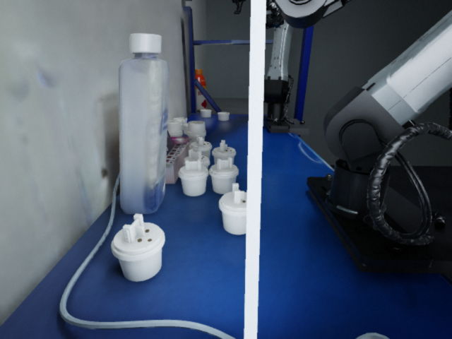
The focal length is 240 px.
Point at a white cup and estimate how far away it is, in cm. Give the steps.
Location: (193, 125)
Endpoints: (187, 127), (205, 127)
Apparent size = 205 − 187 = 18 px
Actual size ≈ 4.6 cm
Depth = focal length × actual size ÷ apparent size = 240 × 4.6 ÷ 18 = 61.3 cm
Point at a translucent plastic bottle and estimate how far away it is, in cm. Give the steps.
Location: (139, 180)
Endpoints: (143, 53), (143, 213)
Apparent size = 213 − 53 = 160 px
Actual size ≈ 21.2 cm
Depth = focal length × actual size ÷ apparent size = 240 × 21.2 ÷ 160 = 31.8 cm
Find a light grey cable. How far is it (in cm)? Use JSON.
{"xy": [222, 335], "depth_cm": 17.7}
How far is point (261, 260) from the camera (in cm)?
26.7
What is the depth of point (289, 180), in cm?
46.5
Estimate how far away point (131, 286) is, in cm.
23.4
